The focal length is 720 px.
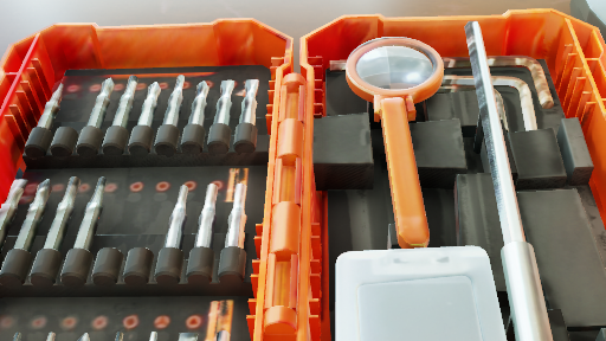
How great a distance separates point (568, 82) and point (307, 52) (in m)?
0.078

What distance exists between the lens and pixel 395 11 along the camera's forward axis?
25.8cm

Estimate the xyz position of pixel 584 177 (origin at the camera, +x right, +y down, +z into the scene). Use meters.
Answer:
(0.073, 0.002, 0.186)

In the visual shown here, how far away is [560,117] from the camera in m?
0.207

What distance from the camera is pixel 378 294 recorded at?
0.477ft

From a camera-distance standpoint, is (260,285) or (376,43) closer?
(260,285)

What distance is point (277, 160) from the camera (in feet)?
0.580

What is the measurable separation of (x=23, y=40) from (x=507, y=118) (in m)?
0.148

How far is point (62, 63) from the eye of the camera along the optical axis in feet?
0.772

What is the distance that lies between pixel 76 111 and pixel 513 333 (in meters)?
0.142

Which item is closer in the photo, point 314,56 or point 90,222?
point 90,222

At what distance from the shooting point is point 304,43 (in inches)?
8.39

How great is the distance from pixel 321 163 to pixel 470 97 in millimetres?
53

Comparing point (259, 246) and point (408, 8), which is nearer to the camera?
point (259, 246)

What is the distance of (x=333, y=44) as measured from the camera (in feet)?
0.735

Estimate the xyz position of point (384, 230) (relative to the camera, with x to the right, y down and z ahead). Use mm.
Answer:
(20, 15, 181)

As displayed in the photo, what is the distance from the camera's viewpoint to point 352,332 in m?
0.139

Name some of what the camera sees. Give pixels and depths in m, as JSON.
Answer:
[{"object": "silver extension bar", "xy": [539, 329], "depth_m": 0.136}, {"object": "orange magnifier", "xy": [404, 81], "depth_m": 0.201}, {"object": "large hex key", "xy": [540, 76], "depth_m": 0.215}]
